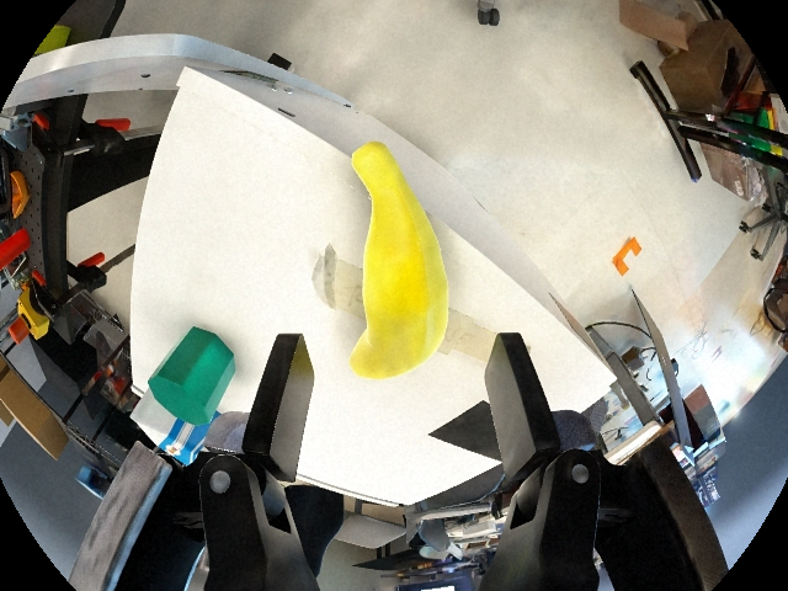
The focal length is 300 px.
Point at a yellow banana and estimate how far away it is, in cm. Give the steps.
Location: (405, 333)
Opposite edges: (363, 259), (443, 261)
Span in pixels = √((443 − 363)² + (261 − 259)²) = 80 px
Real span ≈ 2.6 cm
Distance from the camera = focal length × real span ÷ span in pixels = 300 × 2.6 ÷ 80 = 9.8 cm
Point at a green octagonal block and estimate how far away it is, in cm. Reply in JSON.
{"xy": [206, 361], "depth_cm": 12.9}
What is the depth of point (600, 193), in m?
0.855
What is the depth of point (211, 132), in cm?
9.0
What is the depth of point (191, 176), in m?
0.099
